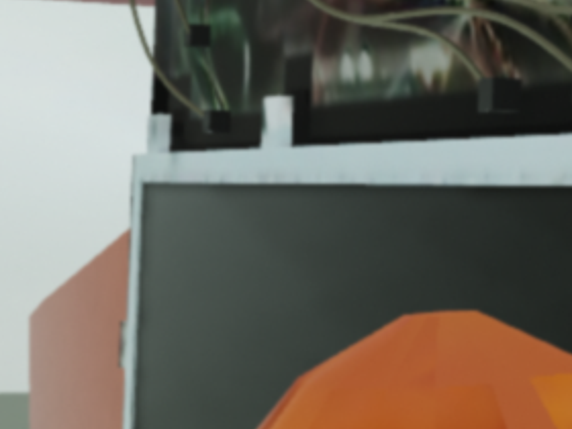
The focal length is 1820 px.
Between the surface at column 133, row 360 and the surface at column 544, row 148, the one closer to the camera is the surface at column 544, row 148.
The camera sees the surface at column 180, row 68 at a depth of 0.55 m.
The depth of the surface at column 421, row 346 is 0.10 m.
